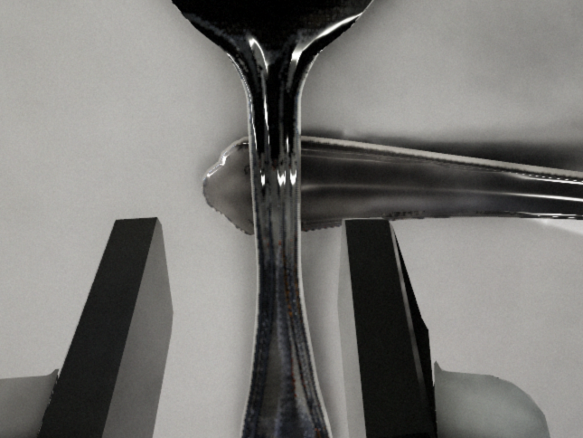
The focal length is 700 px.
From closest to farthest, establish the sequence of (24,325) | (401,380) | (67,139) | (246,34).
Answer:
1. (401,380)
2. (246,34)
3. (67,139)
4. (24,325)

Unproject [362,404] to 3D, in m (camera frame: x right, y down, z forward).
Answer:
(0.007, 0.019, 0.072)

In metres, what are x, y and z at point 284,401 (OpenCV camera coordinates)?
(-0.002, 0.046, 0.180)

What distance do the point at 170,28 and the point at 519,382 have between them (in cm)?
12.6

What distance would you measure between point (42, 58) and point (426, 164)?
0.074 m

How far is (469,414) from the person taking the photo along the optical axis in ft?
0.243

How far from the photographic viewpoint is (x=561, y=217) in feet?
0.451

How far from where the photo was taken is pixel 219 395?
0.618ft

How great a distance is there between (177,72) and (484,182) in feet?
0.203

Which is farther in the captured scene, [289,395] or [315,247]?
[289,395]

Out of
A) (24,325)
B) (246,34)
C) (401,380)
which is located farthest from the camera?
(24,325)

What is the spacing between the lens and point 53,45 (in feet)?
0.410

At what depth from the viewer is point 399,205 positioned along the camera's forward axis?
0.142m

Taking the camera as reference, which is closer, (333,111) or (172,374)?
(333,111)

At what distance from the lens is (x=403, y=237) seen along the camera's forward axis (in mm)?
153

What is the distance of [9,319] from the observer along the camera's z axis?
0.171m

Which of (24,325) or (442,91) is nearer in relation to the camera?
(442,91)

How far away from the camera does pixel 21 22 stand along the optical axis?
122 millimetres

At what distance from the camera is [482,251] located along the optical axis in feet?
0.508

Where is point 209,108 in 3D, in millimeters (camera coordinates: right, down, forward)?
(-16, -21, 133)

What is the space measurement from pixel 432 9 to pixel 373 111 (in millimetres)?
22

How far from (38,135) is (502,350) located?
11.9cm
